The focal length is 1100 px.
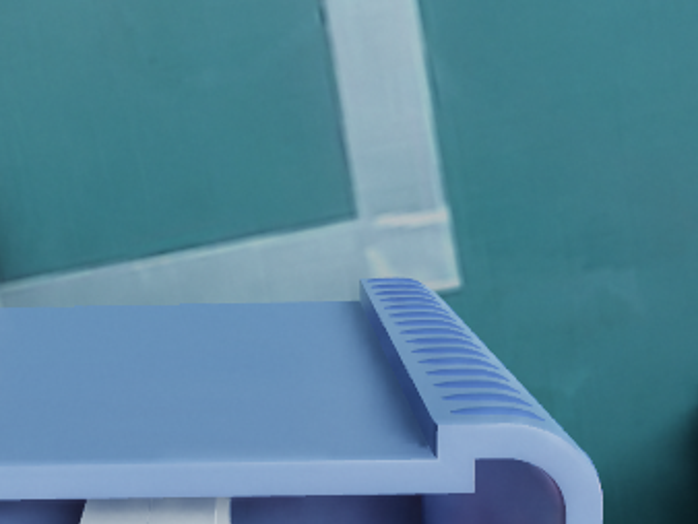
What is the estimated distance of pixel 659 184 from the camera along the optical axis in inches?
9.90

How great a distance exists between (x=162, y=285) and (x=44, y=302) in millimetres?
27

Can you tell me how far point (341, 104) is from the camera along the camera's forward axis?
0.784ft

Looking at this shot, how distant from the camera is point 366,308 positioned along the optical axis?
0.169 metres

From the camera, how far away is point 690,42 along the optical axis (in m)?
0.245

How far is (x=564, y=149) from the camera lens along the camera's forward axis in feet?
0.811

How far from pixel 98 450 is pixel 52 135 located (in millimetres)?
135

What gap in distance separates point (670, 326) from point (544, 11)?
7.6 cm

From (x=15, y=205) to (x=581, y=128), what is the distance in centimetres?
12.4

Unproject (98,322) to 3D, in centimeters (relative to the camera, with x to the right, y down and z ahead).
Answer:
(-3.8, 0.9, 16.3)

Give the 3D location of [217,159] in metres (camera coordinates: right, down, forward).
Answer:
(-0.029, -0.022, 0.238)

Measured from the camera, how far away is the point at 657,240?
254 mm

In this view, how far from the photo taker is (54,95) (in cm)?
23.1

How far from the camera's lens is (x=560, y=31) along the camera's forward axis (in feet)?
0.792

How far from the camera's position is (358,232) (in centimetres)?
24.6

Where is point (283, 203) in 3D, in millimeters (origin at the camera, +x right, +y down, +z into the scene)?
(-15, -13, 242)
